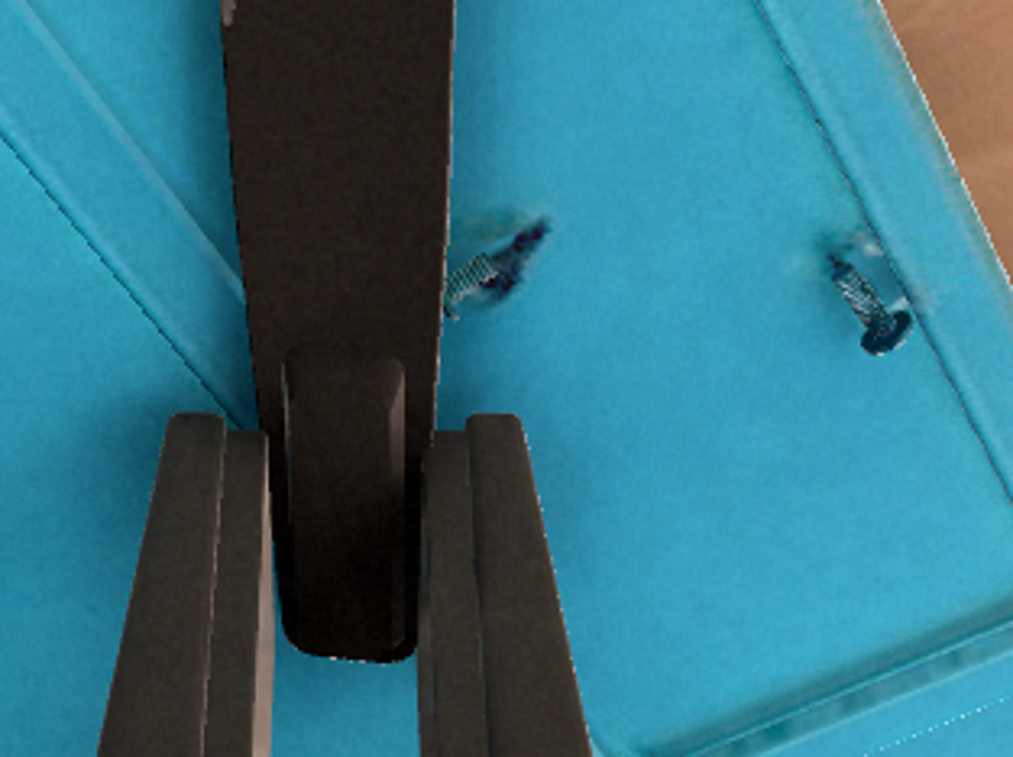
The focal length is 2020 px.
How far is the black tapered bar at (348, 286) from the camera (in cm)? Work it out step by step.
Real span ≈ 1.4 cm
Edges: (242, 286), (442, 286)
Apparent span = 442 - 242 = 200 px
Distance = focal length * real span / apparent span = 2020 * 1.4 / 200 = 14.1 cm
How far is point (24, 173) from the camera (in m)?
0.139
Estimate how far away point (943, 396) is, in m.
0.155
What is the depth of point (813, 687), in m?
0.175
